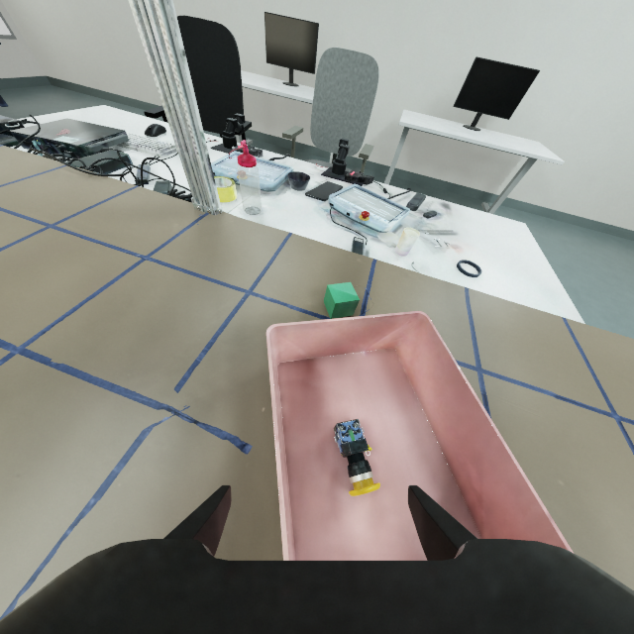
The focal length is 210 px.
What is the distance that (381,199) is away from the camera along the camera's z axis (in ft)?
2.861

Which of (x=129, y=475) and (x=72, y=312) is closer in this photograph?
(x=129, y=475)

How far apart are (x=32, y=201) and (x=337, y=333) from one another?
2.684ft

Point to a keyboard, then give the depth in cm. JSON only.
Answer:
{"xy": [158, 147], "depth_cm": 94.4}

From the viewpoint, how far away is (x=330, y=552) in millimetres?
230

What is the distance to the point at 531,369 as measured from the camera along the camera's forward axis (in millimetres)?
413

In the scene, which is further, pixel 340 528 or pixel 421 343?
pixel 421 343

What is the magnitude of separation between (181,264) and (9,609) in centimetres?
46.1

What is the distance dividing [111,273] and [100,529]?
1.343 feet

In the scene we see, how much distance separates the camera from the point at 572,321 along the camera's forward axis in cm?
51.3

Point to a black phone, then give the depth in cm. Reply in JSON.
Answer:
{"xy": [328, 187], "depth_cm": 94.9}

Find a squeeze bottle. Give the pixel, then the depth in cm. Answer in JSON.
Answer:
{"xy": [251, 179], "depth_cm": 66.2}

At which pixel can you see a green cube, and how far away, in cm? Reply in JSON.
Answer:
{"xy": [342, 293], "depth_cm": 40.0}

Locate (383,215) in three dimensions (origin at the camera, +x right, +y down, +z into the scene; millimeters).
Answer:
(251, -382, 796)

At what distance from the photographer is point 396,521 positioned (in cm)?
25.1

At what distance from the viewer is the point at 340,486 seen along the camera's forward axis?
263 millimetres

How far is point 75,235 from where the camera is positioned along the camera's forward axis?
47.1cm

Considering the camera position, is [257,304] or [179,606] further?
[257,304]

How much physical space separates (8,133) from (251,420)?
5.093 ft

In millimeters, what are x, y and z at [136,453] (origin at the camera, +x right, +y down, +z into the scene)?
(-224, 169, 263)

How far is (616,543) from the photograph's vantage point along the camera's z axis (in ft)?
0.888
